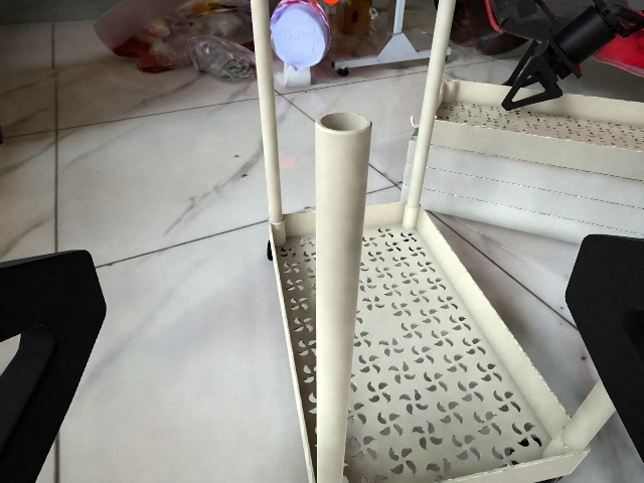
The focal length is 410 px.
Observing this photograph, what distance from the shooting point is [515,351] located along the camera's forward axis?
350mm

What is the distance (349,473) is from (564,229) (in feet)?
1.477

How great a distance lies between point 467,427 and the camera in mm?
324

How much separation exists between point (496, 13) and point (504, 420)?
1052mm

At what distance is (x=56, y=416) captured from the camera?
0.216 ft

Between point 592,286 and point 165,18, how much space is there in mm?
1457

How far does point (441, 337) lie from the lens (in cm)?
39.3

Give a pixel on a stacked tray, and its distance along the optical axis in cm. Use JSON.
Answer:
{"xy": [466, 161], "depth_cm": 56.5}

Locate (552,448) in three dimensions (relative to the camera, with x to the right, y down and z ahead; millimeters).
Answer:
(164, 147, 292)

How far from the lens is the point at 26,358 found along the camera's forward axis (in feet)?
0.210

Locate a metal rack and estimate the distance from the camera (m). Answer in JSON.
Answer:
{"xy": [389, 52], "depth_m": 1.182}

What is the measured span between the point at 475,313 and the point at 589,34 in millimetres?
442

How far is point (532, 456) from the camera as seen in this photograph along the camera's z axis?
0.306m

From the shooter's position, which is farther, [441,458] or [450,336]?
[450,336]

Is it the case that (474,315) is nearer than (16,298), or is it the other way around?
(16,298)

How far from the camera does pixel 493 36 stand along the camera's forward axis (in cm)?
127.1

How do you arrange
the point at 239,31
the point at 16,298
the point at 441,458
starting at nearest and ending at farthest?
the point at 16,298, the point at 441,458, the point at 239,31

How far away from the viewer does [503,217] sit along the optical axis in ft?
1.935

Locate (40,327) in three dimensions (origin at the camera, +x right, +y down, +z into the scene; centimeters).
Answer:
(-4.4, 1.3, 6.4)
